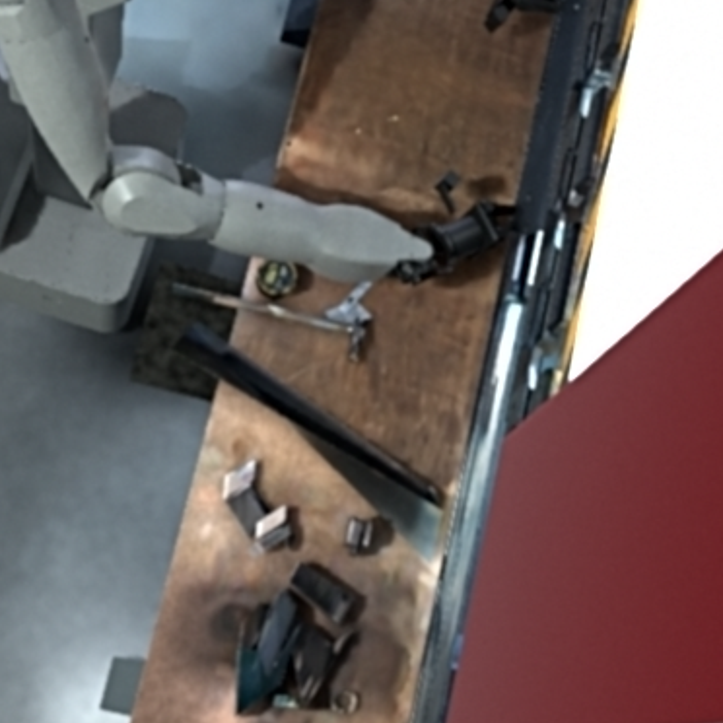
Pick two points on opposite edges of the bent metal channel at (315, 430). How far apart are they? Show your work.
Actual size ≈ 49.6 cm
Edge pixels: (190, 327), (438, 532)
Apparent size = sqrt((438 - 190)^2 + (532 - 327)^2) = 322 px
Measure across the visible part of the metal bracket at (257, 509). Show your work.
Actual size ≈ 12.8 cm
Edge pixels: (235, 470), (277, 543)
Apparent size = sqrt((277 - 235)^2 + (543 - 470)^2) = 84 px
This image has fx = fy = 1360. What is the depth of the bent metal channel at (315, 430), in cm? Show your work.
Depth = focal length * actual size / apparent size = 1360 * 49.6 / 322 = 209.5 cm
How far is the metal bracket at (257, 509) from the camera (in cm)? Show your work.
Depth = focal length * actual size / apparent size = 1360 * 12.8 / 84 = 207.2 cm
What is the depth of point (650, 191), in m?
1.630
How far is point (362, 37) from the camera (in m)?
2.281
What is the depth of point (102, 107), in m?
1.822
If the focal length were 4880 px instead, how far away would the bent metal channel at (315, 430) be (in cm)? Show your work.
Depth = focal length * actual size / apparent size = 4880 * 49.6 / 322 = 751.7 cm
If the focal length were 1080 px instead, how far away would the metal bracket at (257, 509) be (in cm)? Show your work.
Depth = focal length * actual size / apparent size = 1080 * 12.8 / 84 = 164.6 cm
